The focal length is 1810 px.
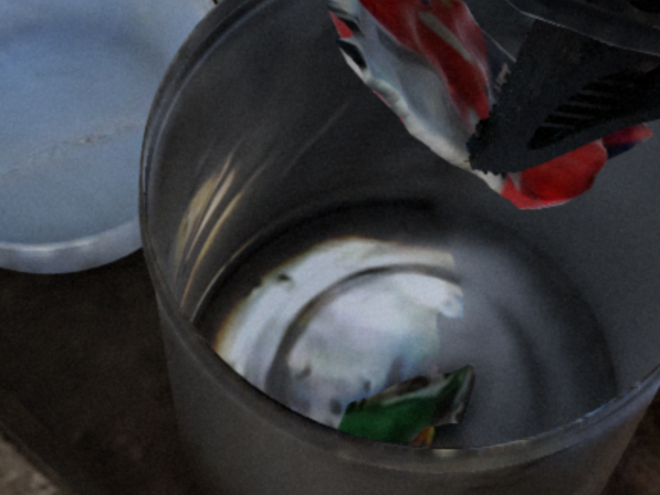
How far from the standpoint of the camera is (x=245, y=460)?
555 millimetres

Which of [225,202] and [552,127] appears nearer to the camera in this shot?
[552,127]

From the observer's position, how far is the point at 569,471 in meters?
0.54

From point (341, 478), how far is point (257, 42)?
148 millimetres

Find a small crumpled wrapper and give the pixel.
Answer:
(405, 405)

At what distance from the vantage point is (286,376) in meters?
0.69

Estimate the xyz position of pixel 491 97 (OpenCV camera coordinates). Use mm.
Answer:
(44, -41, 496)

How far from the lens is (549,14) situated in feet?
1.13

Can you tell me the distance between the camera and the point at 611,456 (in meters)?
0.57

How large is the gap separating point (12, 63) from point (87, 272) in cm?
10.0

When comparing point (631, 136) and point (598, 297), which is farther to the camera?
point (598, 297)

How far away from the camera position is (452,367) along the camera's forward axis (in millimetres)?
688

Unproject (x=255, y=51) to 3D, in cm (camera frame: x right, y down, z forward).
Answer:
(-2.4, -6.3, 58.4)

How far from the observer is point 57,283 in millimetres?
709

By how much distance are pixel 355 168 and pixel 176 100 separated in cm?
15.4

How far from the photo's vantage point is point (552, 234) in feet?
2.27

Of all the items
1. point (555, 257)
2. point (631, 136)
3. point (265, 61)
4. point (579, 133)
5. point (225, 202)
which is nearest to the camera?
point (579, 133)

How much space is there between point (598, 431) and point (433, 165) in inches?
7.97
